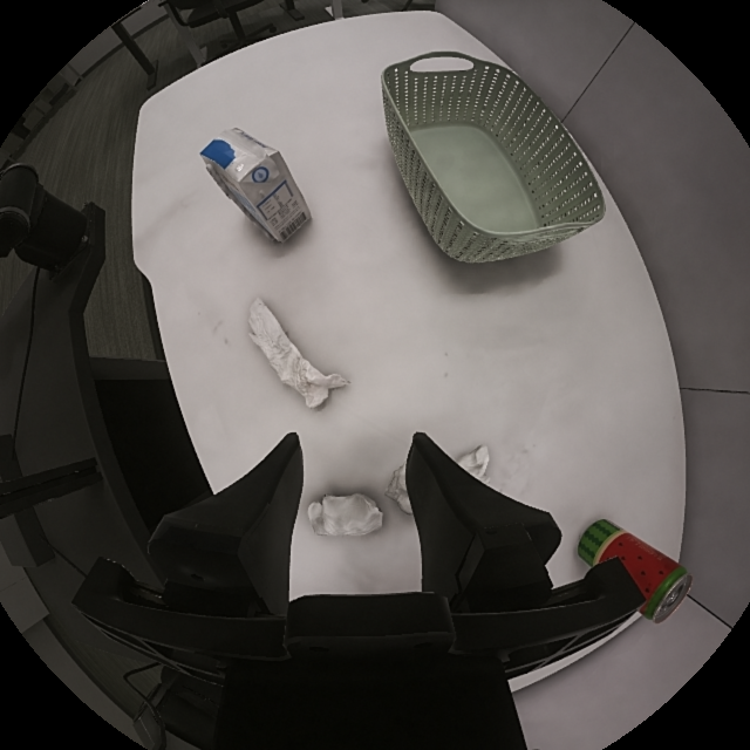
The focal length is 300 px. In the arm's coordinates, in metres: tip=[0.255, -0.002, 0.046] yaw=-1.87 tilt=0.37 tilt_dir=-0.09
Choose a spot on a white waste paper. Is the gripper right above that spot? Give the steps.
White waste paper: at (363, 520)
Going straight down, the gripper lands at: (368, 412)
Offset right in the picture ≈ -0.002 m
Offset up in the picture ≈ -0.093 m
Picture right, in the arm's axes = (cos(yaw), sin(yaw)) = (cos(-1.87), sin(-1.87)) = (-0.295, -0.956)
Picture up, in the arm's axes = (-sin(yaw), cos(yaw)) = (0.956, -0.295)
Move = offset right × picture right + offset up × picture up = -0.002 × (-0.295, -0.956) + (-0.093) × (0.956, -0.295) = (-0.088, 0.029) m
Goal = tip + move = (0.255, -0.002) + (-0.088, 0.029) = (0.167, 0.027) m
Distance to move = √((-0.088)² + 0.029²) = 0.093 m
Lined up (within 0.02 m)? 0.093 ≥ 0.02, so no
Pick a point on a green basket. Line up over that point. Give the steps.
Green basket: at (475, 222)
Going straight down, the gripper lands at: (368, 412)
Offset right in the picture ≈ 0.099 m
Offset up in the picture ≈ 0.183 m
Picture right, in the arm's axes = (cos(yaw), sin(yaw)) = (cos(-1.87), sin(-1.87)) = (-0.295, -0.956)
Picture up, in the arm's axes = (-sin(yaw), cos(yaw)) = (0.956, -0.295)
Move = offset right × picture right + offset up × picture up = 0.099 × (-0.295, -0.956) + 0.183 × (0.956, -0.295) = (0.146, -0.149) m
Goal = tip + move = (0.255, -0.002) + (0.146, -0.149) = (0.401, -0.151) m
Distance to move = √(0.146² + (-0.149)²) = 0.209 m
Lined up to begin with (within 0.02 m)? 0.209 ≥ 0.02, so no
